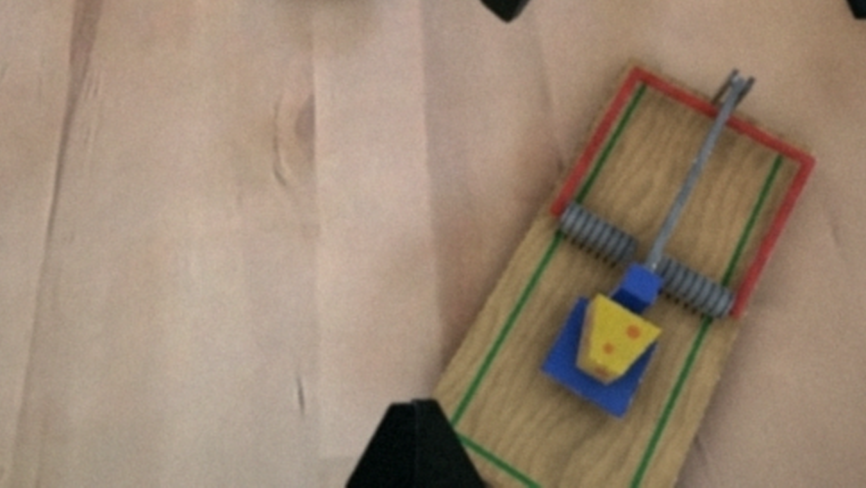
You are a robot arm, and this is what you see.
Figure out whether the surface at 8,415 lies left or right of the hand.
Left.
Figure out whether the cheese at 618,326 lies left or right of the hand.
Right.
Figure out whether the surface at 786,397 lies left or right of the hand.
Right.
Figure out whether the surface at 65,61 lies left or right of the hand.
Left.
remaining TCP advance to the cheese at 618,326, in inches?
3.7 in.
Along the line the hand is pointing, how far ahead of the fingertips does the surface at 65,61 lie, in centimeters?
20.0 cm.
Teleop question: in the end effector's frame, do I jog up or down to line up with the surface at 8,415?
Down.
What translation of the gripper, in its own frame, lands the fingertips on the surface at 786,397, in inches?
Right by 4.9 in; down by 3.7 in; forward by 4.3 in.
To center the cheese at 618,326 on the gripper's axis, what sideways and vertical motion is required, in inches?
Right by 2.3 in; down by 2.1 in.
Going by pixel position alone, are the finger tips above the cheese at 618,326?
No.
